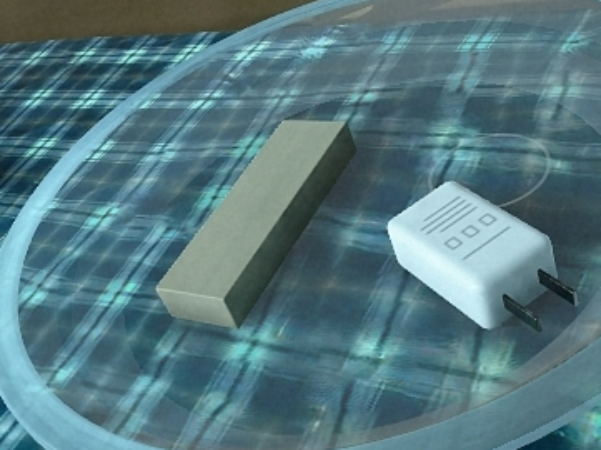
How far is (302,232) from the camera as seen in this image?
0.957 ft

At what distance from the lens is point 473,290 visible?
0.738ft

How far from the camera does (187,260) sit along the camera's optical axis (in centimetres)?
27.8

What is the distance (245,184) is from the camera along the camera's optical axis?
0.301m

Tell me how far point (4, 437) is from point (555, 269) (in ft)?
0.562

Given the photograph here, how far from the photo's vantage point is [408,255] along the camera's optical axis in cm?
25.1

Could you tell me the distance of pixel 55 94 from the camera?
1.476 ft

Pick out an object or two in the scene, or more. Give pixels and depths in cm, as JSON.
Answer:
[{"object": "beige block", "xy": [267, 224], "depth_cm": 27.9}, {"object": "white usb charger", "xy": [460, 237], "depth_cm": 23.9}]

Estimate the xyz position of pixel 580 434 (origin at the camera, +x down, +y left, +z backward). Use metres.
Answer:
(0.049, -0.065, -0.205)

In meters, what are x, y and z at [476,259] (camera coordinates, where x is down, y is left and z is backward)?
(0.009, -0.046, -0.230)

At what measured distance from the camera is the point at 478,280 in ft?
0.737

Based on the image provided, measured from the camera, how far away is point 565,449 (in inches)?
8.02
